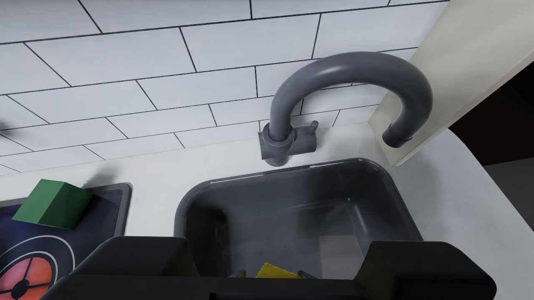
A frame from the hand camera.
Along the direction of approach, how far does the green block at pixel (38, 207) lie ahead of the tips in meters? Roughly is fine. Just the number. 0.05
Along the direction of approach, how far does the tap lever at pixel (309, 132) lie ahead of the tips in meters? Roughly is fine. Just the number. 0.10
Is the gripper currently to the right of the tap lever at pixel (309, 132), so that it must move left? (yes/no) No.
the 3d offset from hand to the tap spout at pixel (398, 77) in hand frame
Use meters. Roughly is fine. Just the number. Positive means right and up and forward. (+0.08, +0.13, +0.03)
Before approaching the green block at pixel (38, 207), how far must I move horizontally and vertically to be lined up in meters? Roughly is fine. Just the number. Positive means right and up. (-0.21, +0.02)
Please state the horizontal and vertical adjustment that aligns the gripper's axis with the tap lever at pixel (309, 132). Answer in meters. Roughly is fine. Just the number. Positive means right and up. (+0.04, +0.08)
